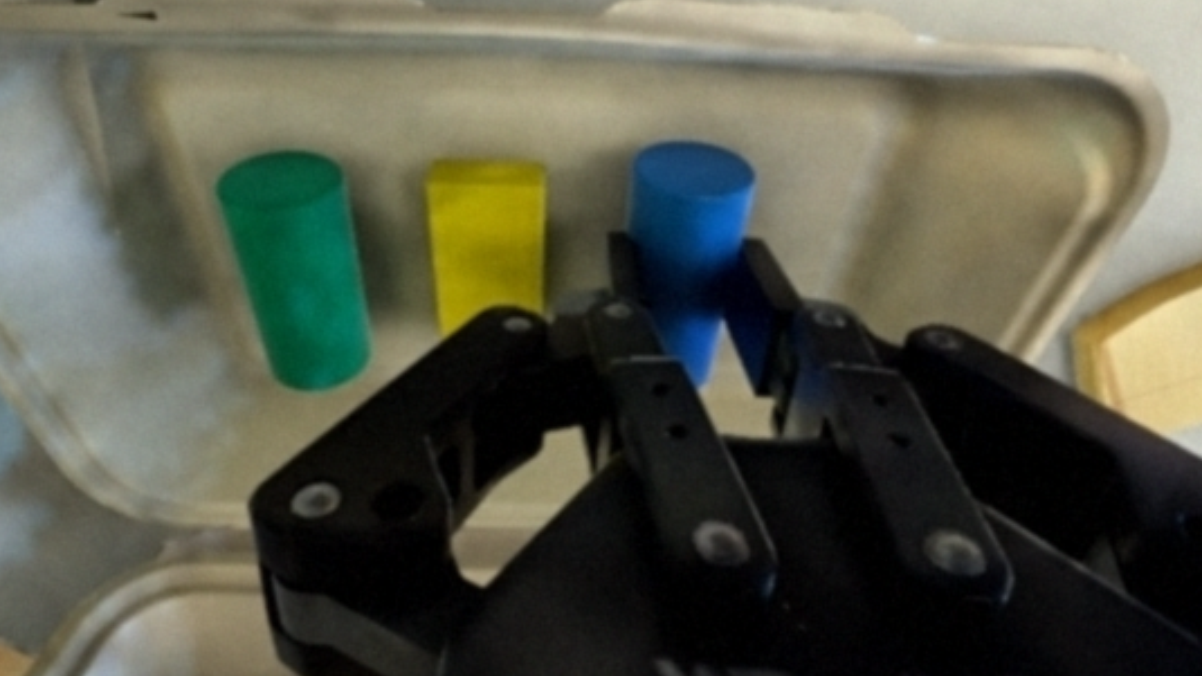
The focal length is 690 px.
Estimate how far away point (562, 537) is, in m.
0.081
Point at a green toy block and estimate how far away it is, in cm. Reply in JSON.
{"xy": [315, 333], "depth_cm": 16.9}
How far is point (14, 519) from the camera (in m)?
0.213
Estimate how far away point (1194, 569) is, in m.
0.081
